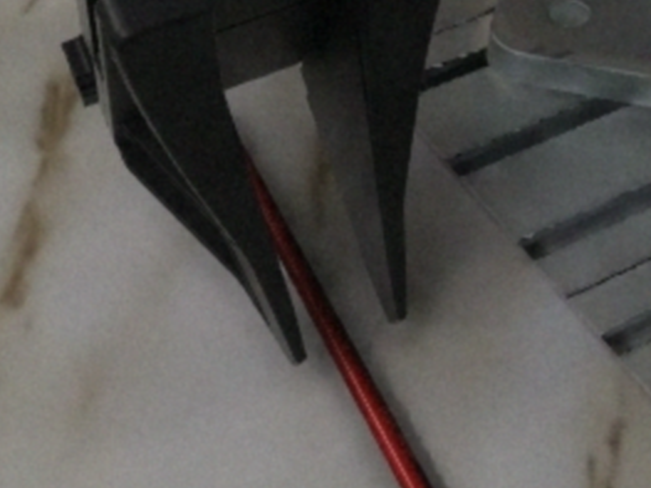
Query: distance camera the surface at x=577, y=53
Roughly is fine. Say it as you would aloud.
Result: thirty-eight centimetres
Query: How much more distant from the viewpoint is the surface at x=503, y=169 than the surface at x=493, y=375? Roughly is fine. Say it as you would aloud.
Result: five centimetres
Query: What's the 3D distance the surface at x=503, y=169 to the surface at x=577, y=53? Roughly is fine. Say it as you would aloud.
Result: five centimetres
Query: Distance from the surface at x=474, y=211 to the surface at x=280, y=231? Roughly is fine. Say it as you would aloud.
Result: six centimetres
